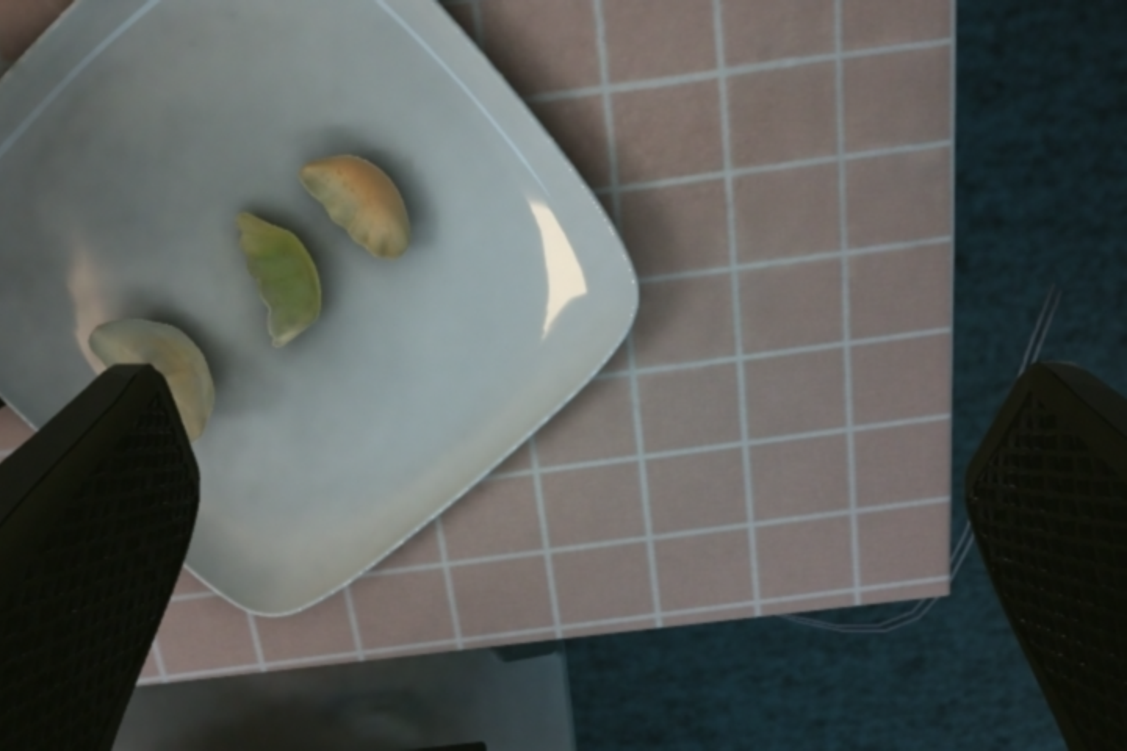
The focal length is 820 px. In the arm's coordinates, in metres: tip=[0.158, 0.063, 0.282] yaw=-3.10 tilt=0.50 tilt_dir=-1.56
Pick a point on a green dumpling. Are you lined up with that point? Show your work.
Green dumpling: at (271, 262)
Where the gripper would land: (530, 247)
Offset right in the image ≈ -0.100 m
Offset up in the image ≈ -0.004 m
Image right, in the arm's axes = (cos(yaw), sin(yaw)) = (cos(-3.10), sin(-3.10)) = (-0.999, -0.042)
Image up, in the arm's axes = (-sin(yaw), cos(yaw)) = (0.042, -0.999)
Move = offset right · image right + offset up · image up = -0.100 · (-0.999, -0.042) + (-0.004) · (0.042, -0.999) = (0.100, 0.008) m
Goal = tip + move = (0.158, 0.063) + (0.100, 0.008) = (0.258, 0.071) m
Length of the move = √(0.100² + 0.008²) = 0.100 m
Lined up (within 0.02 m)? 0.100 ≥ 0.02, so no
